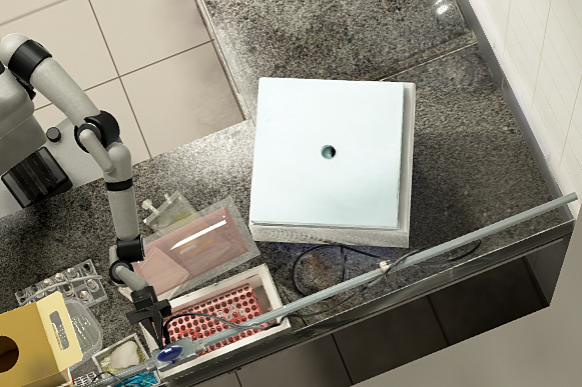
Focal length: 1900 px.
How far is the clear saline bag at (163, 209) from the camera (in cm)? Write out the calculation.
Real span ~ 11.5 cm
Edges: (145, 219), (186, 198)
Span in the image = sqrt((186 - 145)**2 + (219 - 198)**2) = 46 px
Depth = focal length * real span / span in the image = 1900 * 11.5 / 46 = 475.0 cm
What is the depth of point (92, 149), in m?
4.283
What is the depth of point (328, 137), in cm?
448.9
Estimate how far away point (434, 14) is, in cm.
488.1
